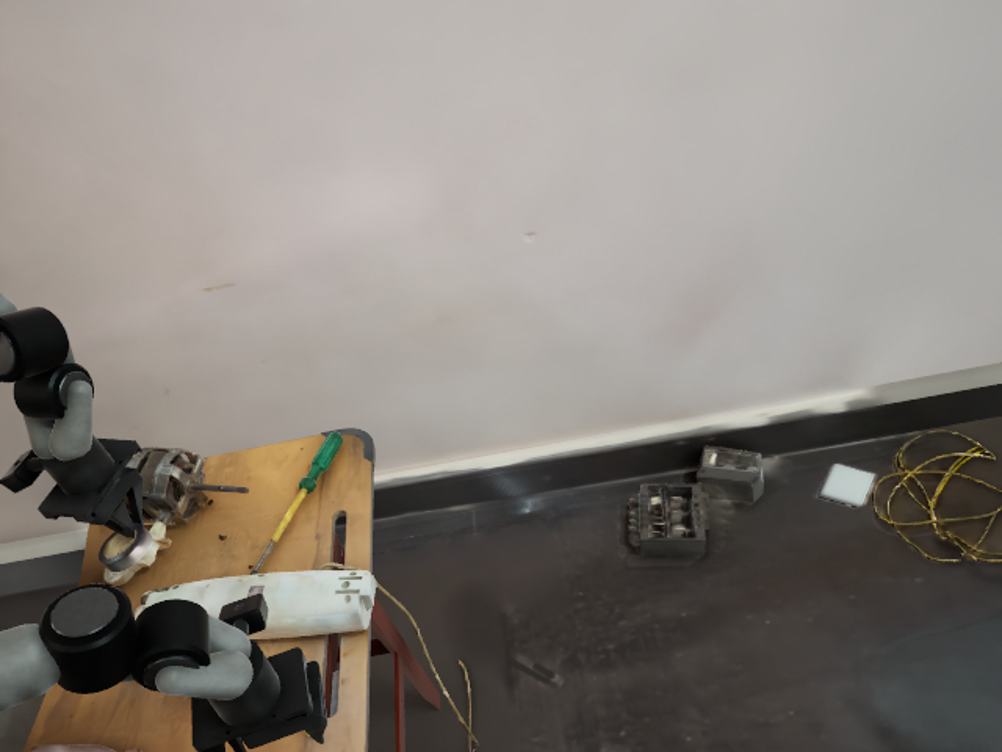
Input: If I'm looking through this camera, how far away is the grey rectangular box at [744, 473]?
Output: approximately 161 centimeters
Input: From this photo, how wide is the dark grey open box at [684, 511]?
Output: approximately 15 centimeters
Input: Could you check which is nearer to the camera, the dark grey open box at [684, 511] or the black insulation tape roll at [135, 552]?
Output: the black insulation tape roll
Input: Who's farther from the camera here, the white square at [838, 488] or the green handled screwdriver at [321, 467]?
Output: the white square
